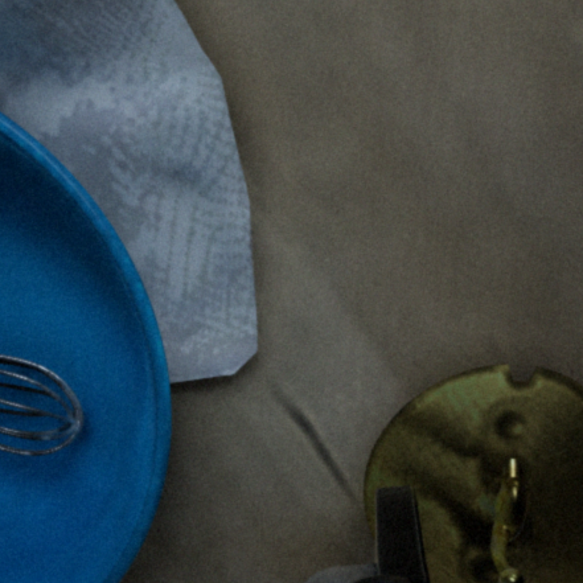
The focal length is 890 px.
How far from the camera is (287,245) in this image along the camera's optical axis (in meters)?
0.186

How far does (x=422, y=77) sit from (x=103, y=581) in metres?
0.113

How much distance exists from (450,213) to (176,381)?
0.217 feet

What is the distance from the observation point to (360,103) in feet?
0.589

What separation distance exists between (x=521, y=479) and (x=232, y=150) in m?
0.090

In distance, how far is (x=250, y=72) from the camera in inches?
7.08

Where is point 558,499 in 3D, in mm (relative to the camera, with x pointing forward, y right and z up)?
(185, 57, -44)

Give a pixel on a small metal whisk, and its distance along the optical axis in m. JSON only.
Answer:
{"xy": [76, 418], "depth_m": 0.181}

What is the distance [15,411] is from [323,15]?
0.102 m

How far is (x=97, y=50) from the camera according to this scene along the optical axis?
0.568 feet

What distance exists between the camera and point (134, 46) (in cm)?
17.4

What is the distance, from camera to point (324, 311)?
0.616 feet

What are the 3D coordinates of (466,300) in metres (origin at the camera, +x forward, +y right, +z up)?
(0.185, 0.037, -0.002)

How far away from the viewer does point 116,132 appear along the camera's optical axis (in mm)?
176

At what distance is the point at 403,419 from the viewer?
18.6cm
